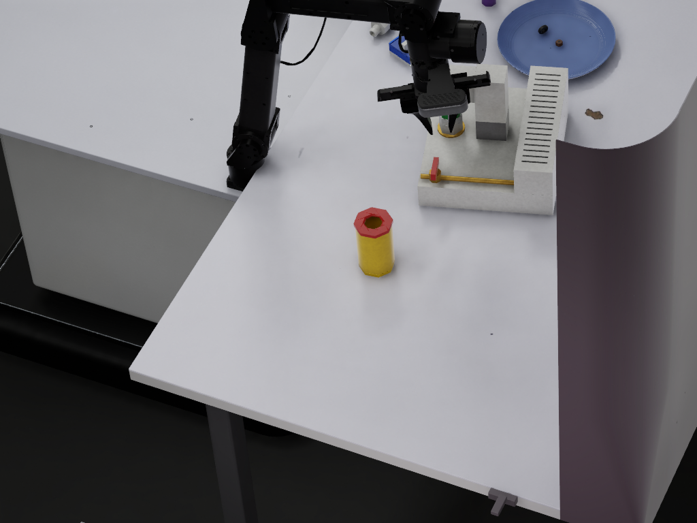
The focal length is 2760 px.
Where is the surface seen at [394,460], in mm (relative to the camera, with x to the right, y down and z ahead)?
(67, 289, 4018)

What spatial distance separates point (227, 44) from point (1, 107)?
0.397 meters

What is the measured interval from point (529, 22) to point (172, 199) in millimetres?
694

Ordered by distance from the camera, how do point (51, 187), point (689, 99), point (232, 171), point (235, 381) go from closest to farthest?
1. point (689, 99)
2. point (235, 381)
3. point (232, 171)
4. point (51, 187)

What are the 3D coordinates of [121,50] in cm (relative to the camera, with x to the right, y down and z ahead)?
(-38.6, -36.0, 468.9)

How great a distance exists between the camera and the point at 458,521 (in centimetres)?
492.4

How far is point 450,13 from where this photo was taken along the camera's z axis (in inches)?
161.03

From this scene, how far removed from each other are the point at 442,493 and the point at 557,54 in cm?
89.1

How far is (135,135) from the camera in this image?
455.1 cm

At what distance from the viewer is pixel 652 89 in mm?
4472

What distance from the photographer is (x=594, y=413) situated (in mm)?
3727

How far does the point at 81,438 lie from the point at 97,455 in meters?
0.052

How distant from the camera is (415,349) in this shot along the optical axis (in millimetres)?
4142

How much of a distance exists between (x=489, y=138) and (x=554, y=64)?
240mm

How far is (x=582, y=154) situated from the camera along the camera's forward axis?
3357mm

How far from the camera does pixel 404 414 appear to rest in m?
4.060

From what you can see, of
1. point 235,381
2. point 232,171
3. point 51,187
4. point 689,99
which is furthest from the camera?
point 51,187

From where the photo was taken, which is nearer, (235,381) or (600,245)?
(600,245)

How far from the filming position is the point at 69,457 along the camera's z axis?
199.87 inches

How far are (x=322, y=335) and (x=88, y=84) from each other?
2.419 ft

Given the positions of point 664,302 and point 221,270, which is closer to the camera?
point 664,302

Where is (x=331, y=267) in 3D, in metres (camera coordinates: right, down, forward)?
(-0.027, 0.009, 4.261)

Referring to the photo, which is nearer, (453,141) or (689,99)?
(689,99)
